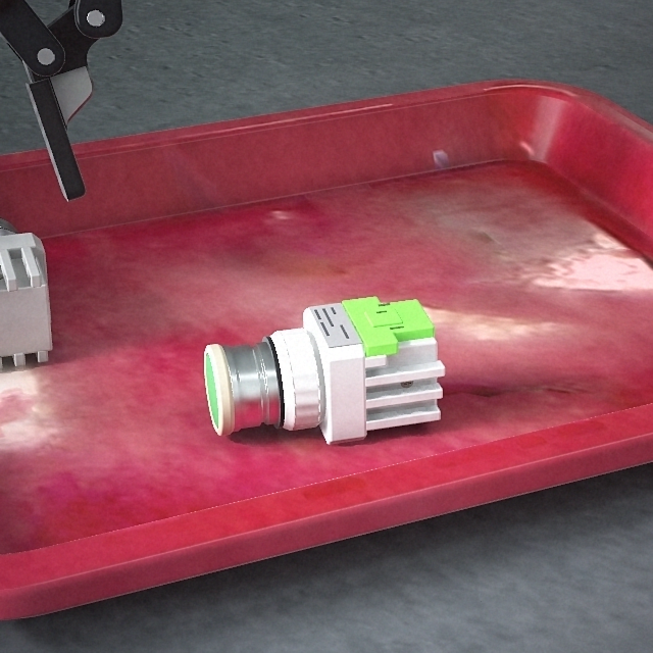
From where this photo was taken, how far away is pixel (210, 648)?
40.5 centimeters
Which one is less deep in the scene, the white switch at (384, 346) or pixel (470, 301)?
the white switch at (384, 346)
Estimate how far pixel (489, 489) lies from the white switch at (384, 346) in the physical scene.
6.2 centimeters
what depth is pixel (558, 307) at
55.3 centimeters
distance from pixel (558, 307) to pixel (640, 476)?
9.6 centimeters
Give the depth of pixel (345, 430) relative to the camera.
47.4 centimeters
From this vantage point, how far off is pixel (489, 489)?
42.1 centimeters
